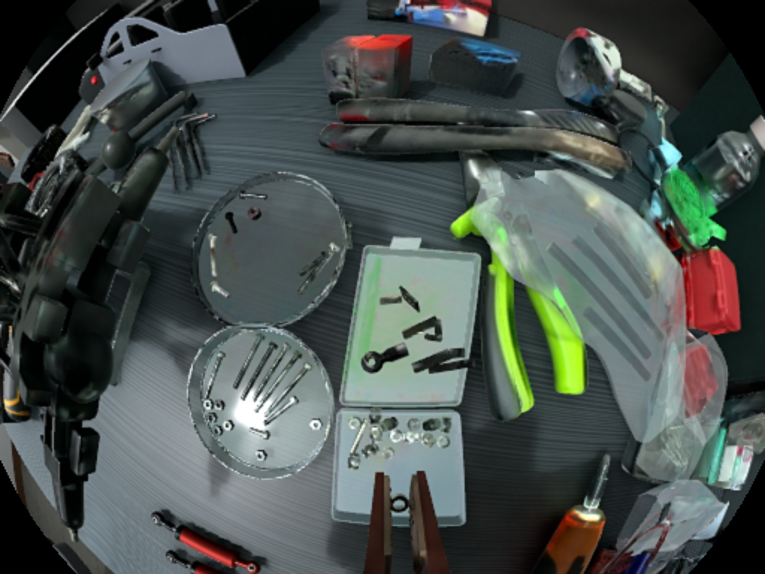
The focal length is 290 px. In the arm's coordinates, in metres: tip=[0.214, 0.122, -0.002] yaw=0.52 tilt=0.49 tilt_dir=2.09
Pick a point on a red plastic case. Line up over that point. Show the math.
Red plastic case: at (705, 317)
Going straight down, the gripper lands at: (398, 484)
Gap right in the picture ≈ 0.199 m
Gap up in the picture ≈ 0.065 m
Picture right, in the arm's axes = (cos(yaw), sin(yaw)) = (cos(0.52), sin(0.52)) = (0.868, 0.497)
Picture up, in the arm's axes = (-sin(yaw), cos(yaw)) = (-0.497, 0.868)
Move = gap right × picture right + gap up × picture up = 0.199 × (0.868, 0.497) + 0.065 × (-0.497, 0.868) = (0.140, 0.155) m
Goal = tip + move = (0.214, 0.122) + (0.140, 0.155) = (0.354, 0.277) m
Length of the move = √(0.140² + 0.155²) = 0.209 m
Lined up before moving (within 0.02 m)? 0.209 ≥ 0.02, so no
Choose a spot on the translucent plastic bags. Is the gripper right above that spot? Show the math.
Translucent plastic bags: at (538, 233)
Going straight down, the gripper lands at: (398, 484)
Gap right in the picture ≈ 0.061 m
Gap up in the picture ≈ 0.109 m
Picture right, in the arm's axes = (cos(yaw), sin(yaw)) = (cos(0.52), sin(0.52)) = (0.868, 0.497)
Picture up, in the arm's axes = (-sin(yaw), cos(yaw)) = (-0.497, 0.868)
Move = gap right × picture right + gap up × picture up = 0.061 × (0.868, 0.497) + 0.109 × (-0.497, 0.868) = (-0.001, 0.125) m
Goal = tip + move = (0.214, 0.122) + (-0.001, 0.125) = (0.213, 0.247) m
Length of the move = √((-0.001)² + 0.125²) = 0.125 m
Lined up (within 0.02 m)? 0.125 ≥ 0.02, so no
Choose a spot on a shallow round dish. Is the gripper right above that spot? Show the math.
Shallow round dish: at (287, 461)
Going straight down, the gripper lands at: (398, 484)
Gap right in the picture ≈ -0.051 m
Gap up in the picture ≈ 0.009 m
Picture right, in the arm's axes = (cos(yaw), sin(yaw)) = (cos(0.52), sin(0.52)) = (0.868, 0.497)
Picture up, in the arm's axes = (-sin(yaw), cos(yaw)) = (-0.497, 0.868)
Move = gap right × picture right + gap up × picture up = -0.051 × (0.868, 0.497) + 0.009 × (-0.497, 0.868) = (-0.049, -0.018) m
Goal = tip + move = (0.214, 0.122) + (-0.049, -0.018) = (0.165, 0.104) m
Length of the move = √((-0.049)² + (-0.018)²) = 0.052 m
Lined up (within 0.02 m)? 0.052 ≥ 0.02, so no
